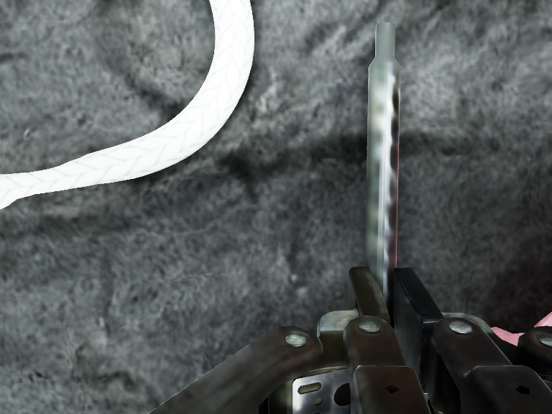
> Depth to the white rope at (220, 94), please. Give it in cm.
17.3 cm.
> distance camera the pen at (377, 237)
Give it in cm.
15.9 cm.
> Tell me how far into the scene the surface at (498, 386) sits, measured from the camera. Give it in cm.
9.2 cm.
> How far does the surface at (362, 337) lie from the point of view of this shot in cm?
11.7 cm.
